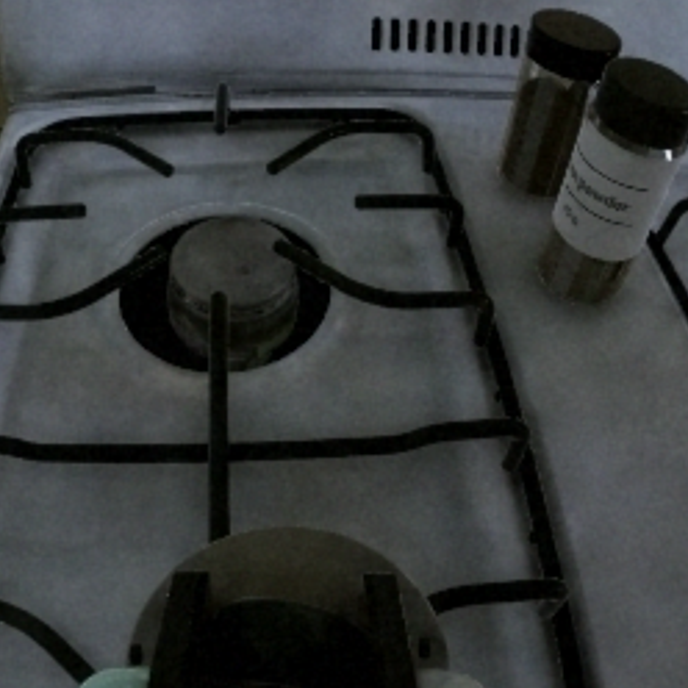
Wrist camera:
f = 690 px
1. Which has more distance from the camera: point column 1, row 398 or point column 370, row 37? Use a full sentence.
Out of point column 370, row 37 and point column 1, row 398, the one further from the camera is point column 370, row 37.
2. camera to the powder spice bottle at column 645, row 162 distance pls
Measure in cm. Use a full sentence.
The camera is separated from the powder spice bottle at column 645, row 162 by 23.4 cm.
3. Is point column 459, row 403 set back farther from the camera than point column 525, row 683? Return a boolean.
True
4. Not the pixel distance, the real one: how far is the powder spice bottle at column 645, row 162 from point column 459, row 403, in cm? Use a full sentence.
The distance of the powder spice bottle at column 645, row 162 from point column 459, row 403 is about 12.4 cm.
5. Find the difference in distance from the camera, point column 51, row 339 versus point column 608, row 442. Measure in cm. Use a full sentence.
Point column 51, row 339 sits deeper in the scene than point column 608, row 442, by 3.9 cm.
